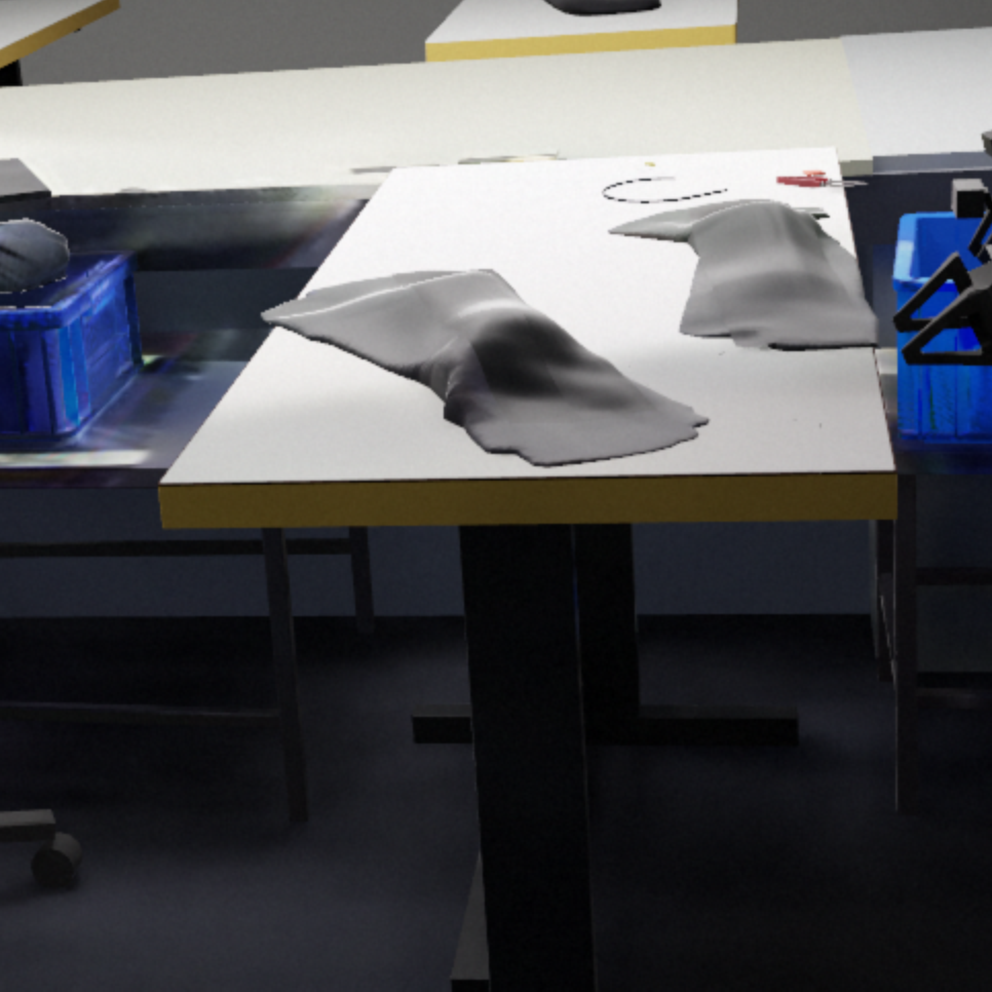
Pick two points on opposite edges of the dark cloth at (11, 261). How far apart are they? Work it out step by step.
Physical size ≈ 9.5 cm
Edges: (7, 222), (14, 291)
Size in the image = √((14 − 7)² + (291 − 222)²) = 69 px
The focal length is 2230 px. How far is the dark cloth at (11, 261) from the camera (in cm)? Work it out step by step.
Depth = focal length × physical size ÷ size in the image = 2230 × 9.5 ÷ 69 = 307.0 cm
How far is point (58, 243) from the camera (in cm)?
303.7
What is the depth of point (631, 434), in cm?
175.2
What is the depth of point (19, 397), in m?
2.78
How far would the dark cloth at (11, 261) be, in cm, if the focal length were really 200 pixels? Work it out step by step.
Depth = focal length × physical size ÷ size in the image = 200 × 9.5 ÷ 69 = 27.5 cm
